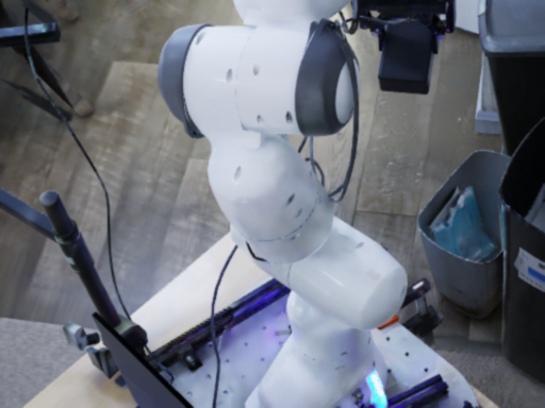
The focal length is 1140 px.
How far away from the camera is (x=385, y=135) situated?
2975 millimetres

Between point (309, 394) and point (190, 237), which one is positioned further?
point (190, 237)

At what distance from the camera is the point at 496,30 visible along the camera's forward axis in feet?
7.569

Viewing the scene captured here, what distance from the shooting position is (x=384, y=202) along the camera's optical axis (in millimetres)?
2856

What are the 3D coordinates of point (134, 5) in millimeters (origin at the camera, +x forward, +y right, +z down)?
(3364, -405, -584)

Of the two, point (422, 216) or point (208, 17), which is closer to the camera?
point (422, 216)

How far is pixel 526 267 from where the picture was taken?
7.188 feet

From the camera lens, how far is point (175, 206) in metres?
2.931

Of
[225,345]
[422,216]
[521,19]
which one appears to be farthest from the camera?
[422,216]

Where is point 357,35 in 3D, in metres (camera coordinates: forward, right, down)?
(3.186, 0.236, -0.470)

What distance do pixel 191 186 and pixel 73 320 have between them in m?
0.464

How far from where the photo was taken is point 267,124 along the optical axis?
1.176 meters

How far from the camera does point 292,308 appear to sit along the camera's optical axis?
5.055ft

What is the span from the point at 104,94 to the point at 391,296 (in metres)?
1.946

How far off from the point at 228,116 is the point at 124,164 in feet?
6.165

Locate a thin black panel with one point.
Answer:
(143, 375)

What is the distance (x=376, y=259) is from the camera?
1.387 metres

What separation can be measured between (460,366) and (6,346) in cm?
107.8
